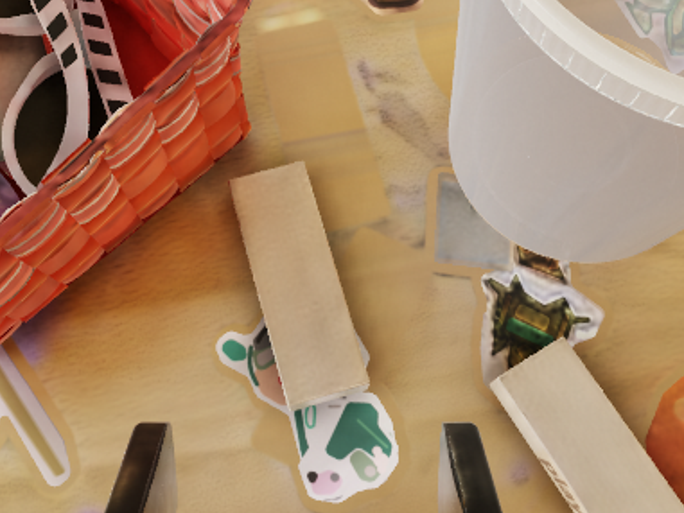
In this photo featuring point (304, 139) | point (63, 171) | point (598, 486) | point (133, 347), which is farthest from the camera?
point (304, 139)

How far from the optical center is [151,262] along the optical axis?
28.1 cm

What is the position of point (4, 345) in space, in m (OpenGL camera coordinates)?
(-0.107, -0.028, -0.272)

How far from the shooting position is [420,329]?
0.906ft

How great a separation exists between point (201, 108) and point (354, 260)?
7.1 centimetres

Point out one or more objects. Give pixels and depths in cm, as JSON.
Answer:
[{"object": "long wooden block", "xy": [595, 486], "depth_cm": 24.9}]

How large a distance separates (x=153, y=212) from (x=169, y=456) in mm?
128

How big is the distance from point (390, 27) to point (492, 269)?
0.095m

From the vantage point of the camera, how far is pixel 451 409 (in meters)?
0.269

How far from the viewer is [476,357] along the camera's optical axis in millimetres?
274

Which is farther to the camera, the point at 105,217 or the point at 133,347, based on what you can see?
the point at 133,347

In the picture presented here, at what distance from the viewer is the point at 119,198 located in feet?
0.810

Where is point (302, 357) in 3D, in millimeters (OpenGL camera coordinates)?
(-12, -30, -258)

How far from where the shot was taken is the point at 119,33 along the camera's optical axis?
0.301m

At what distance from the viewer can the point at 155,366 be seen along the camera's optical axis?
271 millimetres

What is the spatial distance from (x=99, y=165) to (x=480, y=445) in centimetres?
11.6

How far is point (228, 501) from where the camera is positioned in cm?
26.0

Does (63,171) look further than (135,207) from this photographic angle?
No
